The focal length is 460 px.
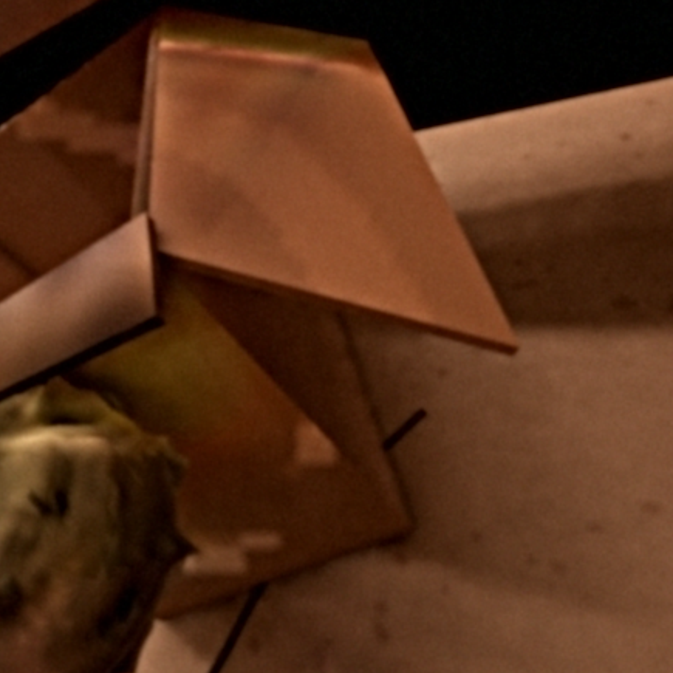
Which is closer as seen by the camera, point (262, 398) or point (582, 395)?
point (262, 398)

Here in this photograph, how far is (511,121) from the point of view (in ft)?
1.844

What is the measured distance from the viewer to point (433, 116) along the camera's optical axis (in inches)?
14.15

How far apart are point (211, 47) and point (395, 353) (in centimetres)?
28.8

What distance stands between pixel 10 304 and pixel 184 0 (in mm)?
293

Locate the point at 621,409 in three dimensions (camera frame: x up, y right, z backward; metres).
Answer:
(-0.049, 0.186, -0.350)

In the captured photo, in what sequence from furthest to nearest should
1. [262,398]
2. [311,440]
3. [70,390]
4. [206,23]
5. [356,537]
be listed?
1. [356,537]
2. [206,23]
3. [311,440]
4. [262,398]
5. [70,390]

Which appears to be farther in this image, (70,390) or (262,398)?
(262,398)

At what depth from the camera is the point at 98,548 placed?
0.343 ft

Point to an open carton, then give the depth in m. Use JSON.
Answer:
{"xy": [113, 191], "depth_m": 0.364}

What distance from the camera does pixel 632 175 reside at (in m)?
0.459

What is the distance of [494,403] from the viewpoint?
1.249 ft

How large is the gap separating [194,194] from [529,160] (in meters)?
0.468

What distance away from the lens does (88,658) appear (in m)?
0.103

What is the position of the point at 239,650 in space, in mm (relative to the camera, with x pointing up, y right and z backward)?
(-234, -77, -336)

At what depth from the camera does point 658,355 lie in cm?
36.3

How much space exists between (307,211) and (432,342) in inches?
11.84

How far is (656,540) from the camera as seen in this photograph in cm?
30.3
